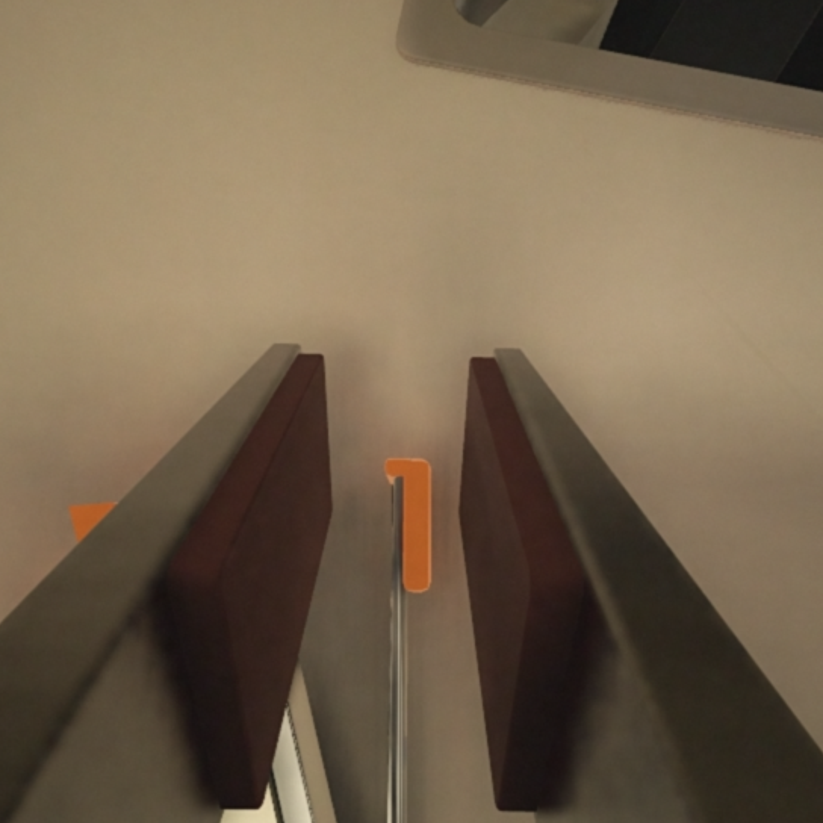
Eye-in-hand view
Seen from the wrist camera, the surface at 509,20 is offset from the fingertips by 2 centimetres right.
On the wrist cam picture, the surface at 584,64 is away from where the fingers aim, vertically, by 5 centimetres up.
For the tool tip to get to the surface at 450,44, move it 1 centimetre right, 5 centimetres up and 6 centimetres forward.
By my estimate, the surface at 584,64 is 10 centimetres from the camera.
From the hand's current position, the surface at 584,64 is to the right.
